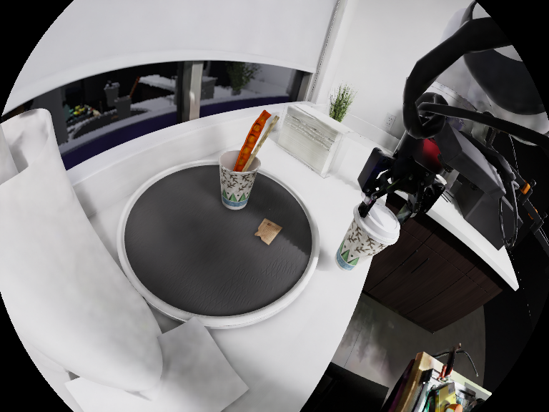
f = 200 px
Estimate the real-world distance between the orange packet at [239, 167] and the grey round turntable at [185, 212].
Answer: About 156 mm apart.
How far does the camera sit from the white paper towel roll at [82, 303]?
Answer: That's 94 mm.
Okay, the orange packet at [239, 167] versus the cup lid at [387, 230]: which one's closer to the camera?
Answer: Looks like the cup lid.
How far is the clear napkin holder at [339, 147] from where the picture was taken?
Answer: Close to 600 mm.
